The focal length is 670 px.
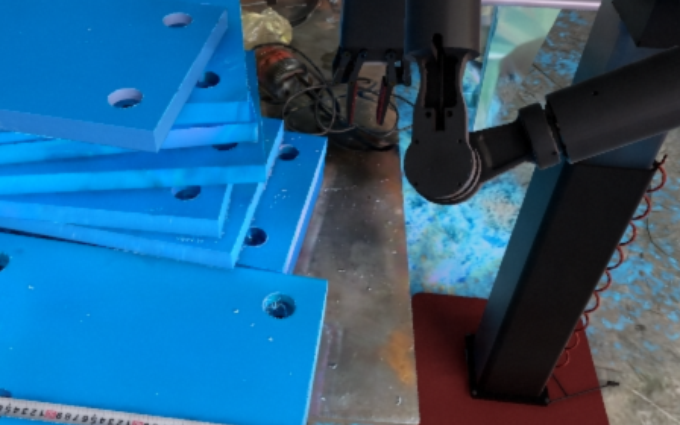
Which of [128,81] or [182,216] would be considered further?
[182,216]

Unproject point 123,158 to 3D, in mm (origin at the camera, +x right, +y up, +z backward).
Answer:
(-294, 74, -887)

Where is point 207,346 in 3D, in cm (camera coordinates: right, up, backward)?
(-16.1, -16.3, -79.7)

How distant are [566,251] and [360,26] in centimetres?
75.2

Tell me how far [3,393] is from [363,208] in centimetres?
61.7

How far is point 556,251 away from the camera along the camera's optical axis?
4.415 ft

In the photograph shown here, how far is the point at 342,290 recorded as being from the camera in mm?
1000

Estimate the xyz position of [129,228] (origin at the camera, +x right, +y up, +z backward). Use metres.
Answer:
(-0.284, -0.021, -0.880)

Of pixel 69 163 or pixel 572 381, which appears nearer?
pixel 69 163

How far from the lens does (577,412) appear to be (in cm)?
169.1

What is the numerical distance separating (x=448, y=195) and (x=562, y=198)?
684 millimetres

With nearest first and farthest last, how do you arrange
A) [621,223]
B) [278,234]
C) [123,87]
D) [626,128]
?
[626,128] → [123,87] → [278,234] → [621,223]

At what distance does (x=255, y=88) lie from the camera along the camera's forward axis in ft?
3.367

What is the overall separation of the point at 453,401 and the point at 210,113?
1.124 metres

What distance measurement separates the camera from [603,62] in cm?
110.2

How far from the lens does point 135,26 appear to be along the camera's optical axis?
88.9 centimetres

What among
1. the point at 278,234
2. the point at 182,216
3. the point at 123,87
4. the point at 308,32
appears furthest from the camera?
the point at 308,32

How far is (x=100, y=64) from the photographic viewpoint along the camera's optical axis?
817 millimetres

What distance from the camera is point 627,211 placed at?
1266mm

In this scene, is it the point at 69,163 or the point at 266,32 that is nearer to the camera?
the point at 69,163

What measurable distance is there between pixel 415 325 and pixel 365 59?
1.137 meters

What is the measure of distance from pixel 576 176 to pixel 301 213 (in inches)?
21.05

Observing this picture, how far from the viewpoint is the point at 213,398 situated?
74.8 centimetres
